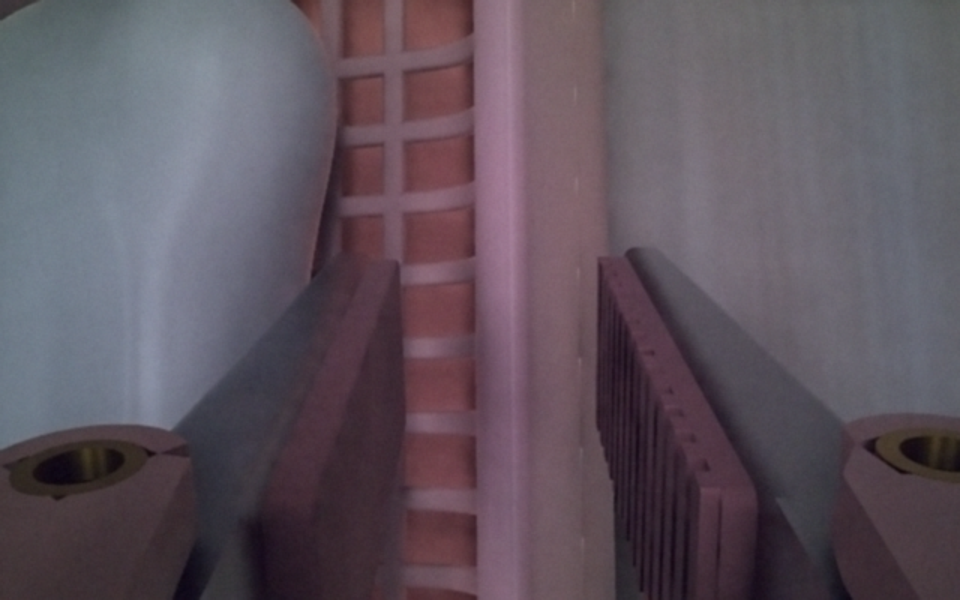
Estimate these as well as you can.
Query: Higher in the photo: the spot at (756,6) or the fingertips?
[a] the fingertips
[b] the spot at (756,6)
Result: b
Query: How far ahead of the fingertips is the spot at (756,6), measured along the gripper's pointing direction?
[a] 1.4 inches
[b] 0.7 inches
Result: a
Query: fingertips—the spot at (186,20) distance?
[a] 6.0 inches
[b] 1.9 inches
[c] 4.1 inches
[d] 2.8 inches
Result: b
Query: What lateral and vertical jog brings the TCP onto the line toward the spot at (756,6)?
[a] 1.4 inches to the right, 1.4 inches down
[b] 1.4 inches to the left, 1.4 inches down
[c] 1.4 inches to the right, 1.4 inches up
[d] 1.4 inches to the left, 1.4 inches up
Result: c
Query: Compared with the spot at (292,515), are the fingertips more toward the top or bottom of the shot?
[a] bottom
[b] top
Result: b
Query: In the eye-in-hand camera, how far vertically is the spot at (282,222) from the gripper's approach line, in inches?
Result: 0.5 inches up
